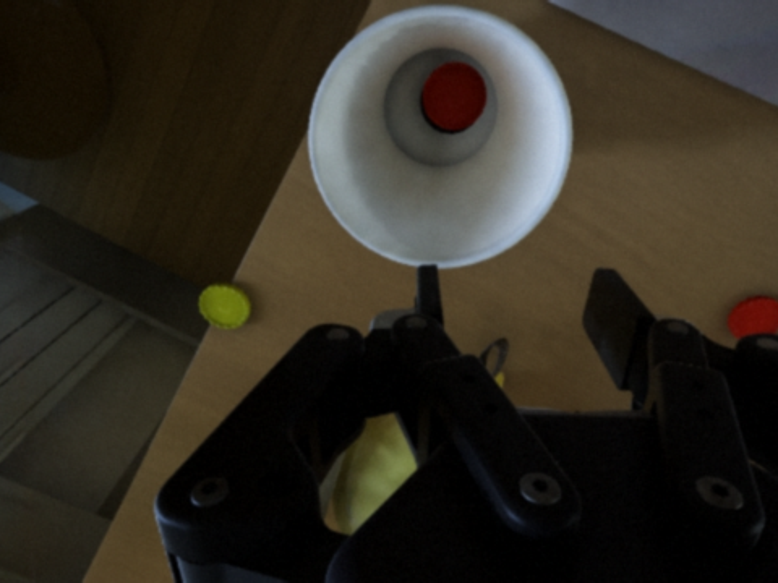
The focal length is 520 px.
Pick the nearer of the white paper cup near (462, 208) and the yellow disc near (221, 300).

the white paper cup

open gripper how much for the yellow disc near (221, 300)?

approximately 3.4 centimetres

